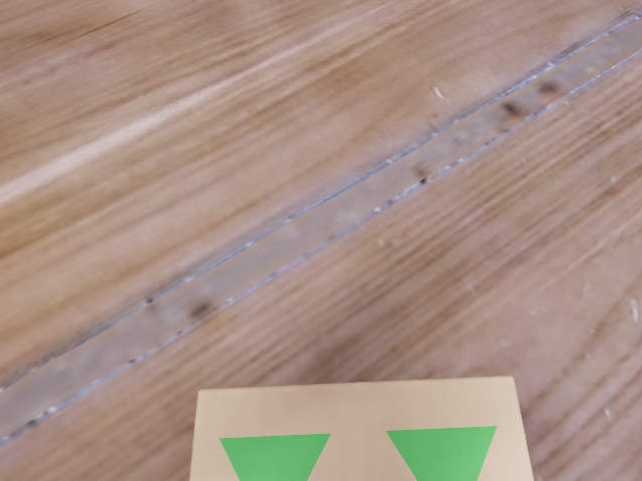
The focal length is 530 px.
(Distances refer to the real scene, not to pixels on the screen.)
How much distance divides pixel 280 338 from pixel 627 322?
0.434 ft

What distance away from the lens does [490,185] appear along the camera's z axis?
9.06 inches

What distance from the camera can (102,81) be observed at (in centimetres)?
27.8

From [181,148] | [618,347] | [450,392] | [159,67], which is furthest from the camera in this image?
[159,67]

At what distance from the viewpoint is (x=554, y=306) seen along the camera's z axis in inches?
7.89

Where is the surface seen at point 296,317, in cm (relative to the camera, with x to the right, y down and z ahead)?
(-0.9, 3.0, 20.6)

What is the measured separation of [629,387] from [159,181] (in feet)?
0.68

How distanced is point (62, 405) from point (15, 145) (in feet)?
0.44

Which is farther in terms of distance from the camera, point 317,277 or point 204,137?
point 204,137

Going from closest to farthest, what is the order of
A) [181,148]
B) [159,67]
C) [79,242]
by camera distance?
[79,242] < [181,148] < [159,67]

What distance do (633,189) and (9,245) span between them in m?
0.27

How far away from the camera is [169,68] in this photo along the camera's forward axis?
0.918ft

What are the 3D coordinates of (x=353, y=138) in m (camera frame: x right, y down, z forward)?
(0.015, -0.048, 0.248)

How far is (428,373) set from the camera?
0.19 m

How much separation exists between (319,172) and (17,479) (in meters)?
0.16

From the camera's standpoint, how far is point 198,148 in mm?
251

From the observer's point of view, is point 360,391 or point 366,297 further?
point 366,297

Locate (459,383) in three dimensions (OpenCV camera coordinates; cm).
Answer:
(2.2, 2.2, 8.2)

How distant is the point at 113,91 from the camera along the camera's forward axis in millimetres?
274

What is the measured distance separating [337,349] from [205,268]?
2.55 inches

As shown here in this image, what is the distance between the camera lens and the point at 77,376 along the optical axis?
20.0cm

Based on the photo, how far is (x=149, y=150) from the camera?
0.828 ft
